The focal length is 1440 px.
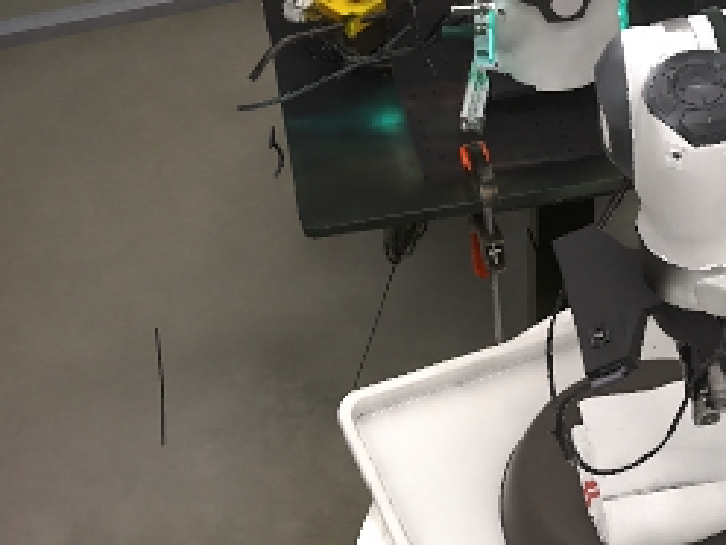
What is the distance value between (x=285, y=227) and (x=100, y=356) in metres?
0.446

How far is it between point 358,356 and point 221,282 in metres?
0.332

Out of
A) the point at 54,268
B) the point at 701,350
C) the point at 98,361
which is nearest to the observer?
the point at 701,350

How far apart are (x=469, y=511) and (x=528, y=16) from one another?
1.844 feet

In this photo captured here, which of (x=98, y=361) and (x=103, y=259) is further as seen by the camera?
(x=103, y=259)

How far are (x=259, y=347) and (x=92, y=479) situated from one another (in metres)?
0.381

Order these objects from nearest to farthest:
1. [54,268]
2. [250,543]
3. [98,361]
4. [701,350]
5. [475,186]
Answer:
1. [701,350]
2. [475,186]
3. [250,543]
4. [98,361]
5. [54,268]

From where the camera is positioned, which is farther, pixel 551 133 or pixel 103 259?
pixel 103 259

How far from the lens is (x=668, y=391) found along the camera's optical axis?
132.6 cm

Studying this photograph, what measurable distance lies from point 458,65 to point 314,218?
0.288 m

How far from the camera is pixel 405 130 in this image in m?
1.672

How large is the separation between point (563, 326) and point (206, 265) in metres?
1.323

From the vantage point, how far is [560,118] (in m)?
1.647

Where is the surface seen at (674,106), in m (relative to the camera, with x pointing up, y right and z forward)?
(0.106, 0.200, 0.927)

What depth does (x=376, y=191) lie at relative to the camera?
5.244 ft

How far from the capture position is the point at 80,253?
2.776 meters

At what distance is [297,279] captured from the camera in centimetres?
266.3

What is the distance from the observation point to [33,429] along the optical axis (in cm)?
246.2

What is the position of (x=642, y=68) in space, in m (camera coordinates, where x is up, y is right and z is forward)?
(0.139, 0.191, 0.987)

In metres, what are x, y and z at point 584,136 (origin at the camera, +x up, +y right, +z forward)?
(0.153, 0.249, 1.625)

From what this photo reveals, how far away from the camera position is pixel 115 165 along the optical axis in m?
2.961

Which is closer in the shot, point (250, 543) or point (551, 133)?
point (551, 133)

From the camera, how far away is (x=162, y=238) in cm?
278.3
